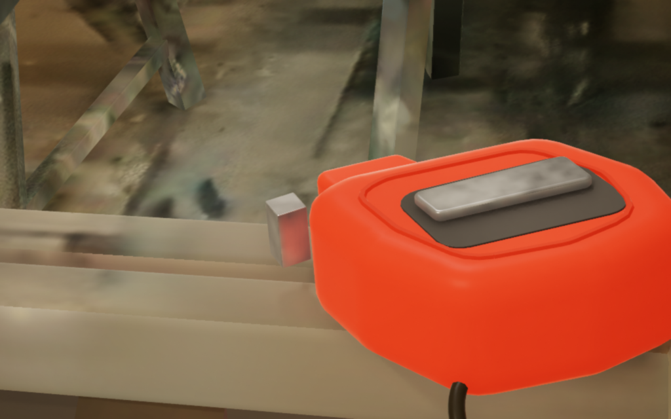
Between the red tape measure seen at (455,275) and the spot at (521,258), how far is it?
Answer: Between the spot at (521,258) and the red tape measure seen at (455,275), the distance is 0.014 m.
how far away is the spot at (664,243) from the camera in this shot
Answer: From the viewpoint of this photo, the spot at (664,243) is 0.429 m away.
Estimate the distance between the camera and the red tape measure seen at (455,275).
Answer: The photo places the red tape measure seen at (455,275) at a depth of 0.420 m.
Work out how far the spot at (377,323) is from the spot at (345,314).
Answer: The estimated distance from the spot at (345,314) to the spot at (377,323) is 0.013 m.
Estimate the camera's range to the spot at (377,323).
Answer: The spot at (377,323) is at a depth of 0.440 m.
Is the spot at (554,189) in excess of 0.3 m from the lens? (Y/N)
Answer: Y
